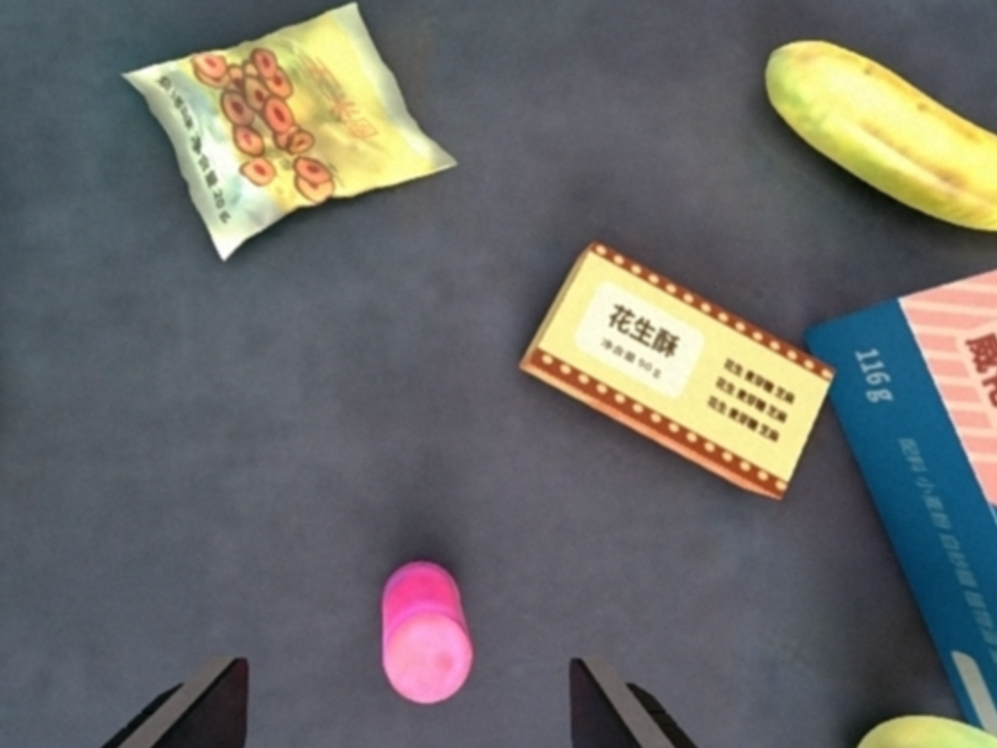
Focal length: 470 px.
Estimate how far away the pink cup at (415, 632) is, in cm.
15.1
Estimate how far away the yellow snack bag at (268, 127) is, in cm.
21.4
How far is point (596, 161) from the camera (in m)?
0.228
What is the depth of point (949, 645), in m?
0.211
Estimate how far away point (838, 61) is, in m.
0.208
